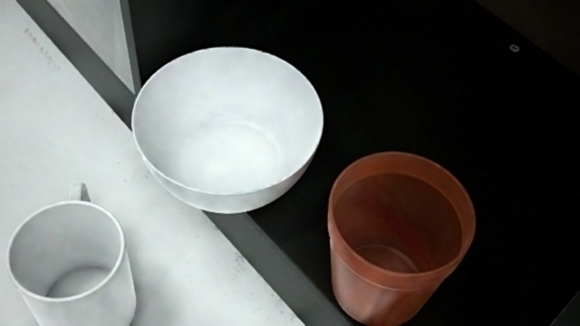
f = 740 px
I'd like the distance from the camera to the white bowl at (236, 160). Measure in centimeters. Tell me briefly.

It's roughly 48 centimetres from the lens.

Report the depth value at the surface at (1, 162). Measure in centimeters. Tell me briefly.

The depth is 57 centimetres.

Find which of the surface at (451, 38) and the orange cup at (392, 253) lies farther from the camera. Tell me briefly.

The surface at (451, 38) sits farther back.

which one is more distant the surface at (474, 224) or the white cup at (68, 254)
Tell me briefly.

The white cup at (68, 254).

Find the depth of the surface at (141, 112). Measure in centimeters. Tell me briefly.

Maybe 46 centimetres.

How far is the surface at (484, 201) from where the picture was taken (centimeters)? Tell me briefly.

Depth: 48 centimetres.

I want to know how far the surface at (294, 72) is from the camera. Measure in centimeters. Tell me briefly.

The surface at (294, 72) sits about 47 centimetres away.

